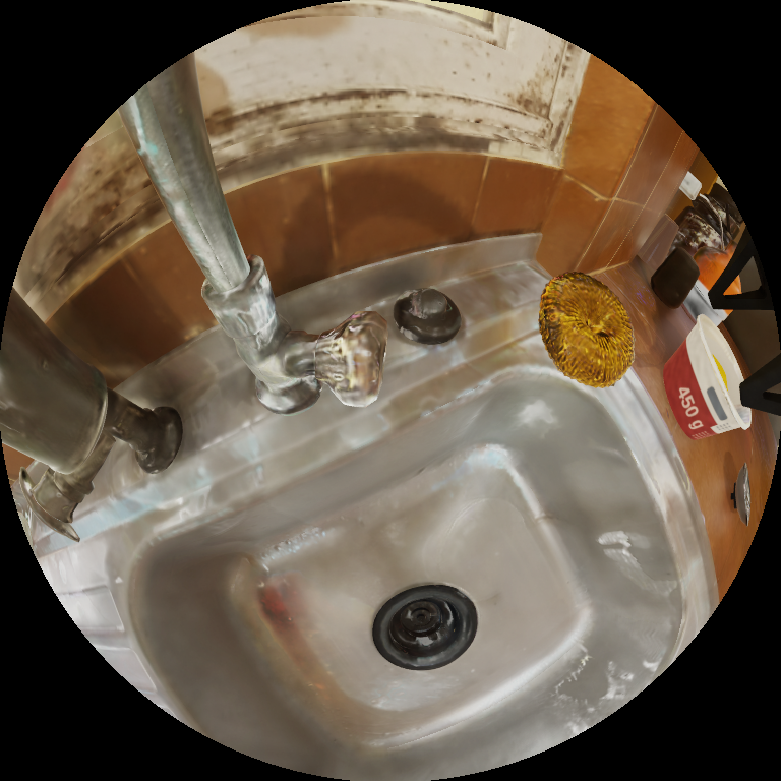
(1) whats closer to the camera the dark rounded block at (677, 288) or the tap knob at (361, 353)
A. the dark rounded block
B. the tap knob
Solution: B
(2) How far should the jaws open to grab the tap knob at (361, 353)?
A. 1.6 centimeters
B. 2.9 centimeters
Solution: B
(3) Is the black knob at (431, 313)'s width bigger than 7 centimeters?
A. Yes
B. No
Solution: B
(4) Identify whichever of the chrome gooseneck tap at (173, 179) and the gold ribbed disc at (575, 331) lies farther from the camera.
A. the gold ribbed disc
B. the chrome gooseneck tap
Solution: A
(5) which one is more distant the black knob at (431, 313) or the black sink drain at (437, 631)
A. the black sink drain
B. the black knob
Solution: A
